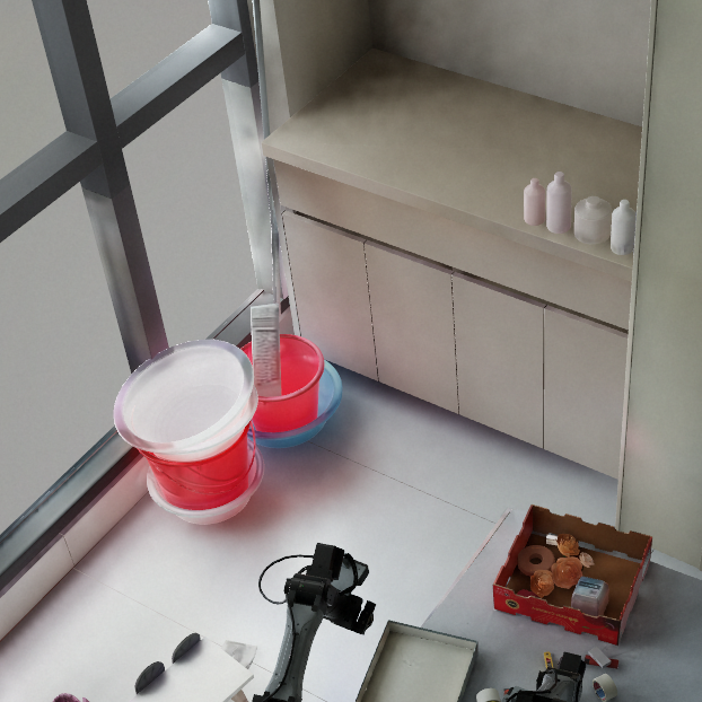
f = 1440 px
Question: Find out if the spot at pixel (623,498) is farther than 230 cm from the camera
(A) No
(B) Yes
Answer: B

Question: How far back is the footstool at (200,689) relative to the grey green tray at (397,686), as seen by the camera?
(A) 48 cm
(B) 33 cm
Answer: A

Question: In terms of distance to the camera, which is greater: the spot at pixel (549,603) or the spot at pixel (585,18)?
(A) the spot at pixel (585,18)
(B) the spot at pixel (549,603)
Answer: A

